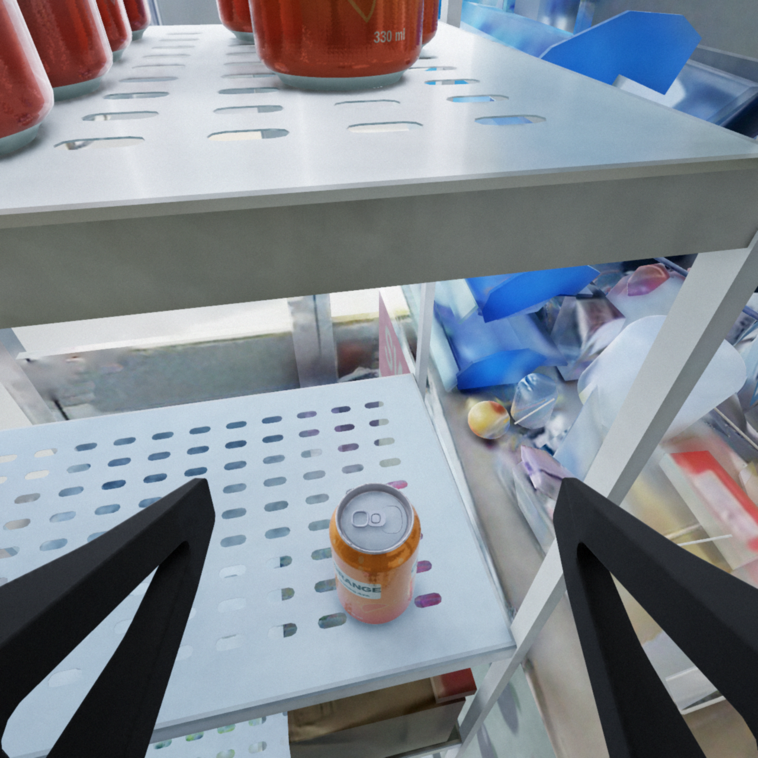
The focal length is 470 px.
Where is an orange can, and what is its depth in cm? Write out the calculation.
Location: (380, 521)
Edges: (331, 553), (418, 553)
Apparent span = 418 - 331 = 87 px
Real span ≈ 6.0 cm
Depth = focal length · real span / apparent span = 470 · 6.0 / 87 = 32.4 cm
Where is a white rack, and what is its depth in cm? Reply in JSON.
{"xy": [304, 234], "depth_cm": 10.6}
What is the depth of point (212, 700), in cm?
33.6
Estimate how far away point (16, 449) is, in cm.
50.4
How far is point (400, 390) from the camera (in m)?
0.572
